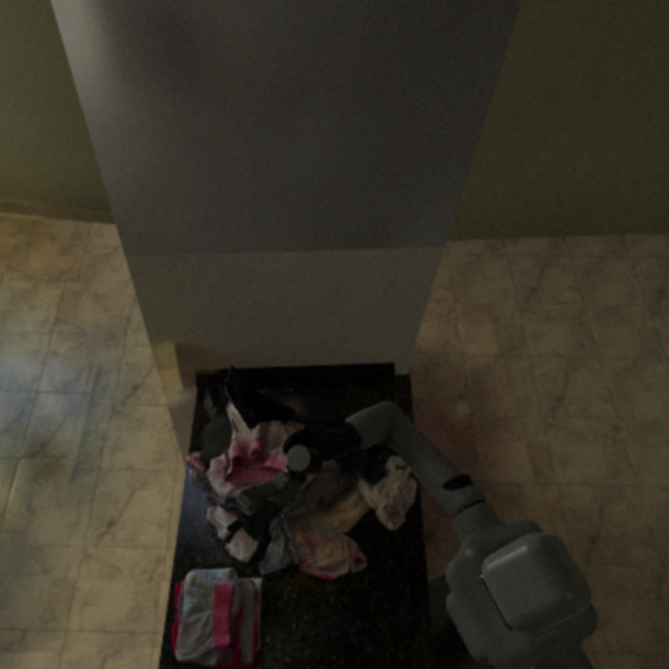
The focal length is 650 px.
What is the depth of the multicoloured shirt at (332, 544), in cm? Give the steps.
Actual span ≈ 16.0 cm
Endpoints: (297, 552), (354, 540)
Apparent span = √((354 − 297)² + (552 − 540)²) = 58 px
Distance = focal length × actual span ÷ apparent span = 650 × 16.0 ÷ 58 = 179.3 cm
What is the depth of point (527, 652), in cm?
125.8
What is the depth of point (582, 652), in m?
1.269
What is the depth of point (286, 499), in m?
1.458
